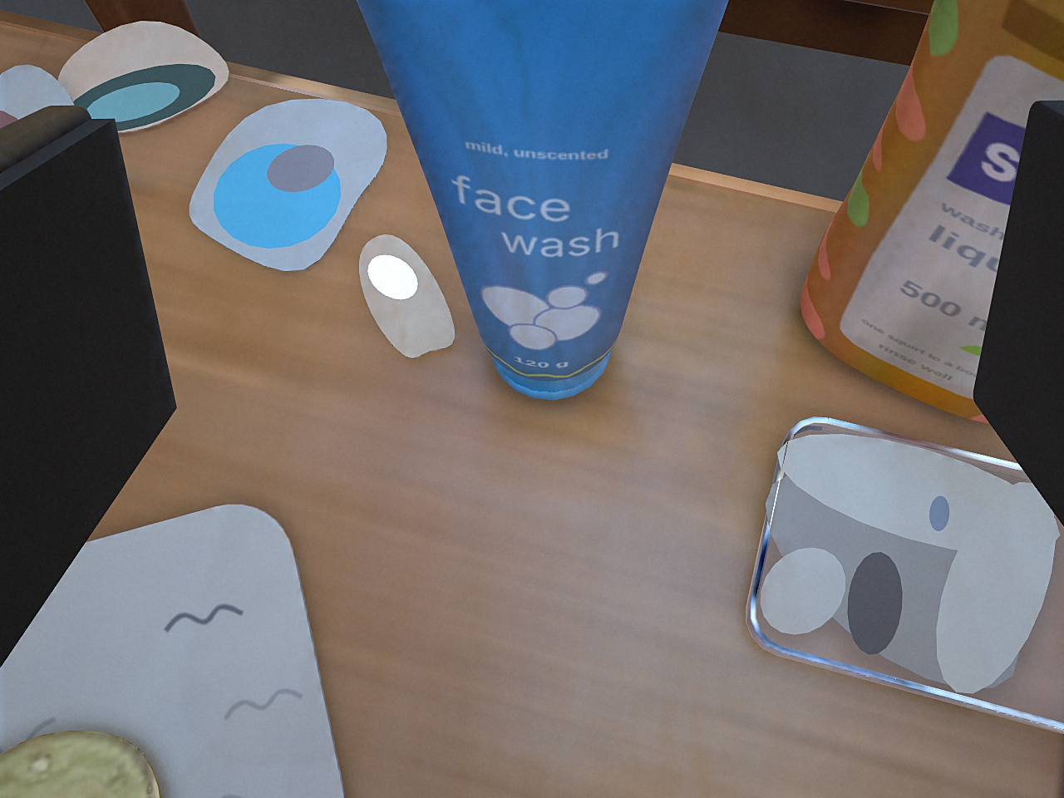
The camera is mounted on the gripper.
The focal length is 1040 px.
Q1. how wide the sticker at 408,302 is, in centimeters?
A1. 2.3 centimeters.

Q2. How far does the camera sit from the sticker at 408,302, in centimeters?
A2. 33.1 centimeters.

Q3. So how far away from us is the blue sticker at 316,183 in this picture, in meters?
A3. 0.347 meters.

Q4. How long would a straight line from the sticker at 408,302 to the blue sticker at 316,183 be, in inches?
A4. 2.2 inches.

